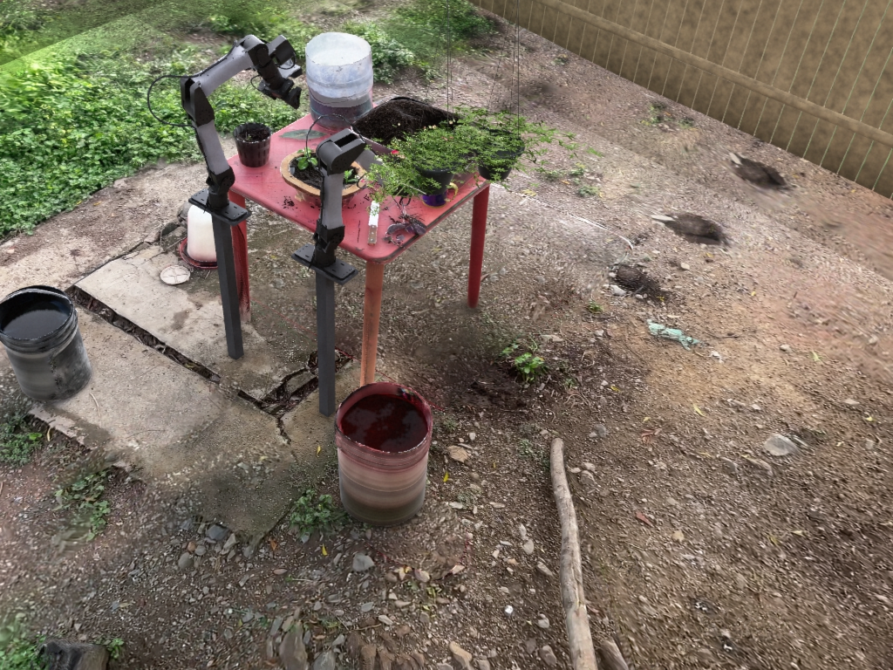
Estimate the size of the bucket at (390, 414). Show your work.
Actual span ≈ 47.1 cm
Opposite edges: (379, 525), (384, 381)
Apparent span = sqrt((384 - 379)^2 + (525 - 381)^2) = 144 px
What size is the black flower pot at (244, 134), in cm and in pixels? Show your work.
Actual span ≈ 16.1 cm
Opposite edges: (250, 123), (260, 166)
Apparent span = sqrt((260 - 250)^2 + (166 - 123)^2) = 44 px
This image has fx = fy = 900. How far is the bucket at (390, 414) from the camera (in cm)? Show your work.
Depth = focal length * actual span / apparent span = 900 * 47.1 / 144 = 294.4 cm
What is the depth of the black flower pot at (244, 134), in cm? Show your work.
Depth = focal length * actual span / apparent span = 900 * 16.1 / 44 = 329.3 cm
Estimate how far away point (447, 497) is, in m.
3.061
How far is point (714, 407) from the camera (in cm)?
350.0
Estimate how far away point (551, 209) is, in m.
4.403
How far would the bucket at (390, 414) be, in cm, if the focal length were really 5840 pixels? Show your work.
Depth = focal length * actual span / apparent span = 5840 * 47.1 / 144 = 1910.2 cm
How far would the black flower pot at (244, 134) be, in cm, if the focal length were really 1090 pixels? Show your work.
Depth = focal length * actual span / apparent span = 1090 * 16.1 / 44 = 398.8 cm
